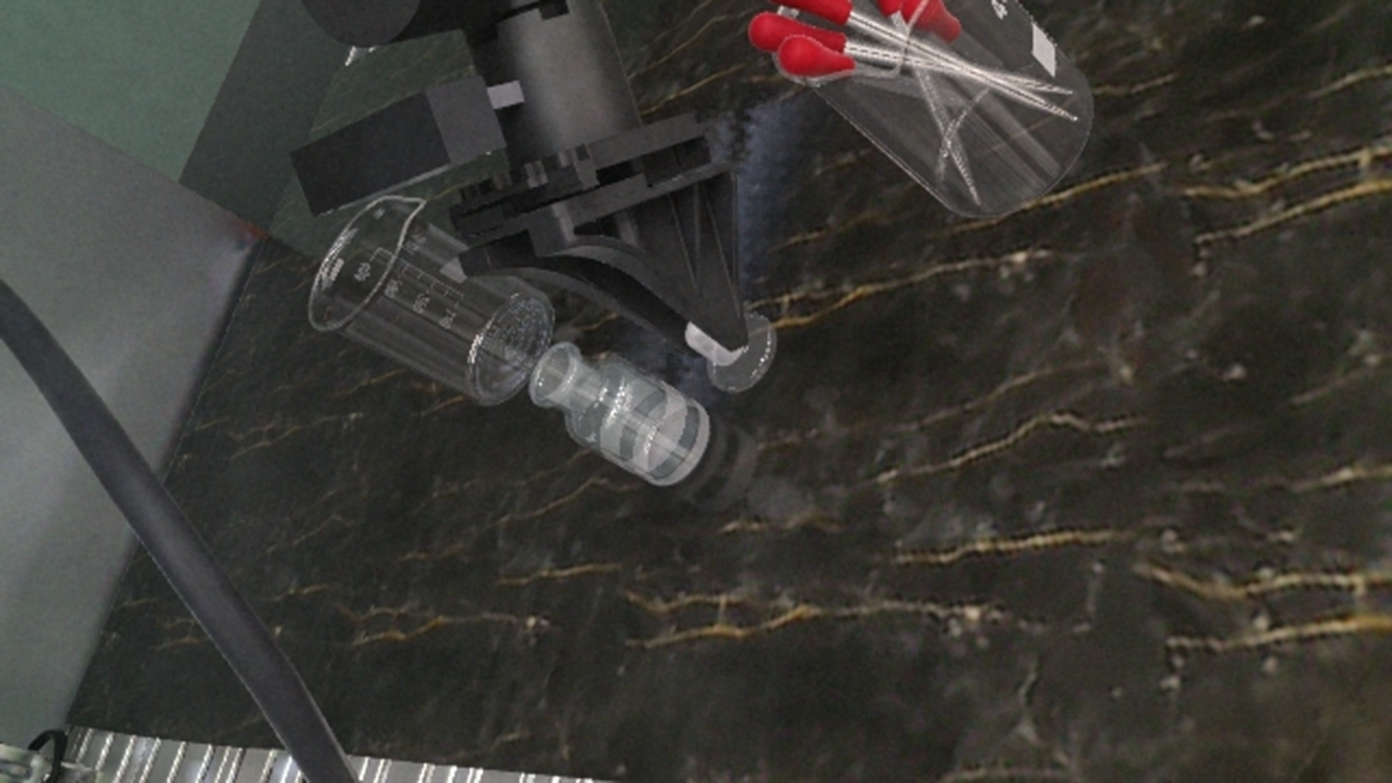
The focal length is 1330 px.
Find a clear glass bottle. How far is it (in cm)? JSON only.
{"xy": [638, 431], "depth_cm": 59.2}
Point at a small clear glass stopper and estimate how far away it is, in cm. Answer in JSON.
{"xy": [718, 359], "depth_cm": 58.1}
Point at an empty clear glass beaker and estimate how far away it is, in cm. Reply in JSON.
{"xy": [370, 286], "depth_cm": 76.0}
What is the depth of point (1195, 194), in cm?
48.6
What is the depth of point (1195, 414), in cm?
44.7
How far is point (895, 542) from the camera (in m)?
0.514
